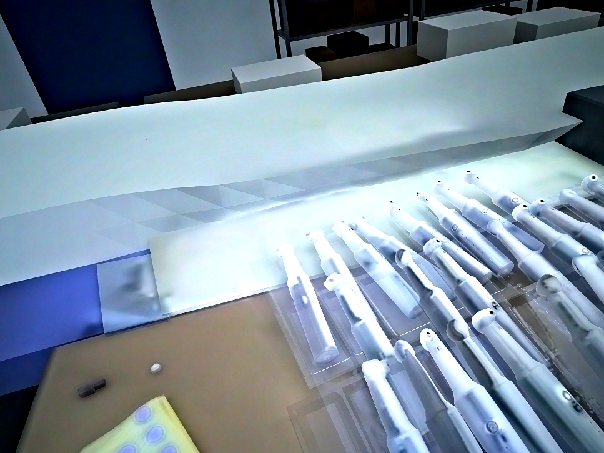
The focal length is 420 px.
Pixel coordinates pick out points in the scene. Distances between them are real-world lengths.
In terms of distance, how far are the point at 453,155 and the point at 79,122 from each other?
93.3 centimetres

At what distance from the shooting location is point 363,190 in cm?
78.2

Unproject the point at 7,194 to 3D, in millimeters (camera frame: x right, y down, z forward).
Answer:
(-558, -60, 790)

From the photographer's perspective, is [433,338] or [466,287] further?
[466,287]

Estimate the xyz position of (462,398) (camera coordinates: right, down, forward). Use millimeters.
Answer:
(144, 154, 372)

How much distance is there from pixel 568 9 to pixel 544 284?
1.617 m

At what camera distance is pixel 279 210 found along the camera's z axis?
75.5 centimetres

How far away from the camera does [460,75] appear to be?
3.524 ft

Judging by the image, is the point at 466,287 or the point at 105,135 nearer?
the point at 466,287

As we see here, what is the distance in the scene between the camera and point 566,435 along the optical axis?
36.7 cm

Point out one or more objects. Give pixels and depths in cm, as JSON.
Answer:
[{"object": "white tube", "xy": [533, 268], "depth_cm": 52.1}, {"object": "translucent sheet", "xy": [123, 298], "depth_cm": 62.5}]

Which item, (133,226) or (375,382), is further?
(133,226)

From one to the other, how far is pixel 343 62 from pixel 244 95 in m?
0.631

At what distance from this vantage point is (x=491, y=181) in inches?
29.92

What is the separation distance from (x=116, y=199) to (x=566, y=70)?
106.0cm

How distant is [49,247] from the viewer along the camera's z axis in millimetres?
713

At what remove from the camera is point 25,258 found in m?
0.704

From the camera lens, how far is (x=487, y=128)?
0.807 meters
